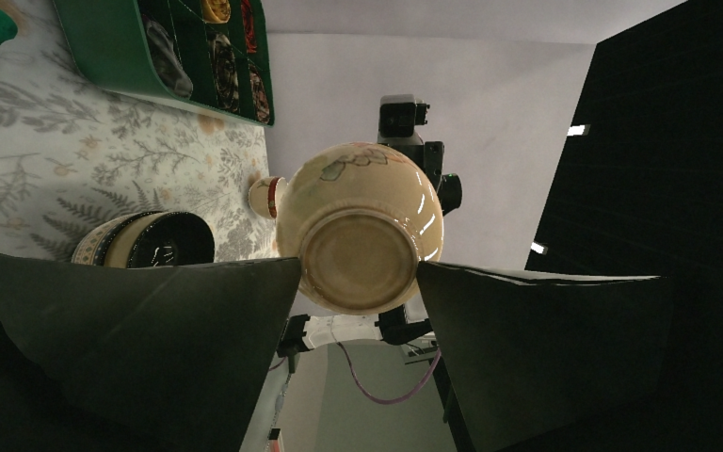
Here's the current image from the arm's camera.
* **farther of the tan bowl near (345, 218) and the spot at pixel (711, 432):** tan bowl near (345, 218)
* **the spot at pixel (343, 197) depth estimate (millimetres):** 93
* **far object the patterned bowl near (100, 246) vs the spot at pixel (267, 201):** spot at pixel (267, 201)
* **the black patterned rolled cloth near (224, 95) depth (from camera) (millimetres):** 346
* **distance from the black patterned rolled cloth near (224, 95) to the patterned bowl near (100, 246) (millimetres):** 282
